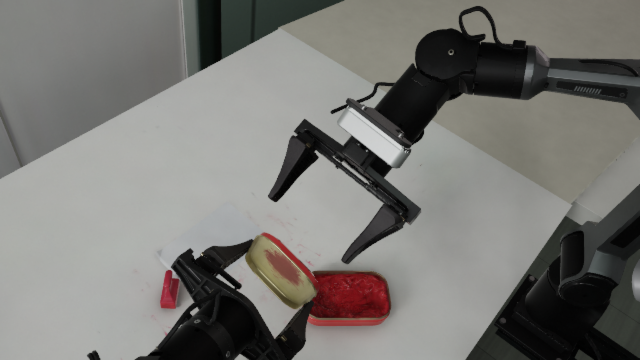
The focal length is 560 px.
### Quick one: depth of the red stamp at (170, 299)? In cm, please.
approx. 79.9 centimeters

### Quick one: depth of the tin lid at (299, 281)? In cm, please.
approx. 60.0 centimeters

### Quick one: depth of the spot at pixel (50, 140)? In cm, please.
approx. 151.5 centimeters

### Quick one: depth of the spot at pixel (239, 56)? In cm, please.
approx. 122.9 centimeters

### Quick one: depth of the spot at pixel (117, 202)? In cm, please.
approx. 92.5 centimeters

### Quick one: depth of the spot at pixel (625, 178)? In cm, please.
approx. 115.5 centimeters

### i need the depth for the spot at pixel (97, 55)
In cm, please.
approx. 146.1 centimeters

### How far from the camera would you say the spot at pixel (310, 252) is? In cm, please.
approx. 90.6 centimeters

